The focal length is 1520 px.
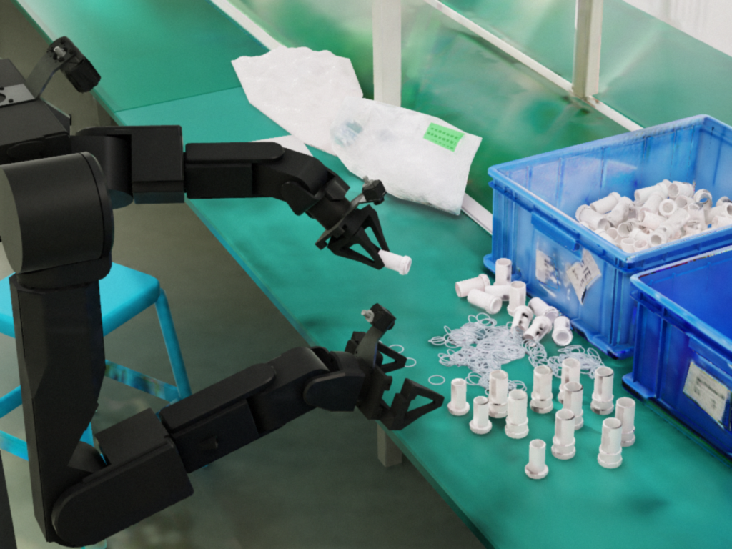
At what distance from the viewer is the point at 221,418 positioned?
6.057 feet

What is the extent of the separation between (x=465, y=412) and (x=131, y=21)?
173.5 centimetres

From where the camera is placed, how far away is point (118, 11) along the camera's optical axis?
3560 mm

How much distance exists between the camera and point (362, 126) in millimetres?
2724

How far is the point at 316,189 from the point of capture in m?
2.318

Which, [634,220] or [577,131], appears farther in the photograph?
[577,131]

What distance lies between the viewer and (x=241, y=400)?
1.855 m

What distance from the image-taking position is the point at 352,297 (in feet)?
7.869

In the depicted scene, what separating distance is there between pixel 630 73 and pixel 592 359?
112.5 centimetres

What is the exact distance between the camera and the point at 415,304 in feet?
7.794

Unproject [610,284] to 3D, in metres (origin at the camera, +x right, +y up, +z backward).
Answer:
(0.355, -0.015, -2.203)

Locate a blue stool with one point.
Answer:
[124,292]

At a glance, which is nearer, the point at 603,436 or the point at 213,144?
the point at 603,436

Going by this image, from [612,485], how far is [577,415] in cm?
13.2

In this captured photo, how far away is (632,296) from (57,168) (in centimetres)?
83.9

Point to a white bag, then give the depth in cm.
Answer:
(287, 90), 307.2 cm

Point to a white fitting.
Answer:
[391, 259]

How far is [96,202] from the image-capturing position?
5.392 ft

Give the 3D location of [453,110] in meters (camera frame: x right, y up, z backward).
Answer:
(0.177, 0.331, -3.067)
